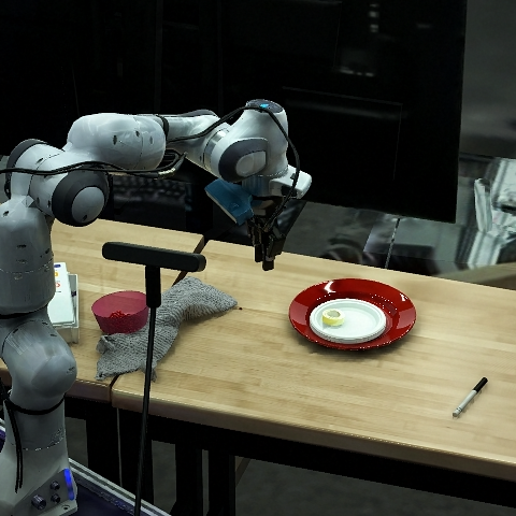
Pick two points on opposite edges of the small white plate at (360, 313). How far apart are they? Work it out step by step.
Actual span ~ 15.5 cm
Opposite edges: (309, 321), (385, 321)
Span in pixels = 385 - 309 = 76 px
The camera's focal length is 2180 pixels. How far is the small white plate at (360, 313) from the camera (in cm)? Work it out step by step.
Distance from the camera = focal length * actual span / span in pixels = 2180 * 15.5 / 76 = 444.6 cm
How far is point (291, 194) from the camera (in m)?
4.156
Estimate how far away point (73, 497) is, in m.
4.111
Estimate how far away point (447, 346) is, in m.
4.400
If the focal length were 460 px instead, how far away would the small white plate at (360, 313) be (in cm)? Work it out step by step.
Distance from the camera = focal length * actual span / span in pixels = 460 * 15.5 / 76 = 93.8 cm
